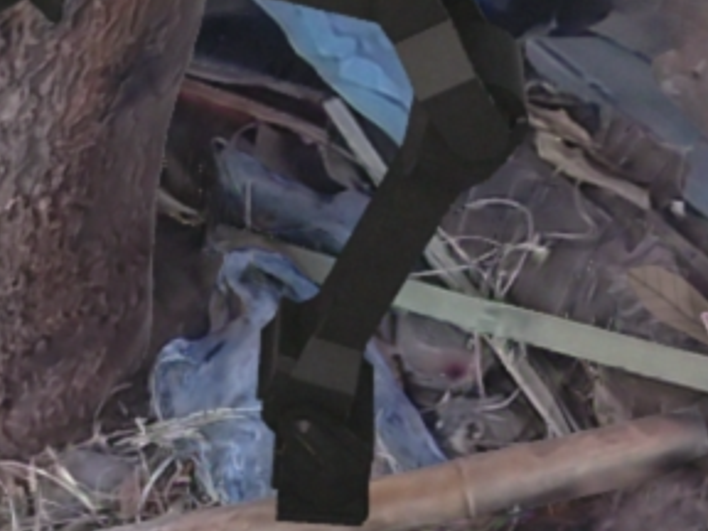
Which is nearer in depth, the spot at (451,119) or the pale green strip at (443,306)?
The spot at (451,119)
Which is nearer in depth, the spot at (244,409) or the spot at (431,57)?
The spot at (431,57)
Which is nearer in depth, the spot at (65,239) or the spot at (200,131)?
The spot at (65,239)
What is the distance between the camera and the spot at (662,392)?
1.4 m
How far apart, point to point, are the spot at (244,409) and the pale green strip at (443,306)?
0.2 m
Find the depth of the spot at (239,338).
1.4 m
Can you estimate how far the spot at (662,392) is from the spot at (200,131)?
0.5 m
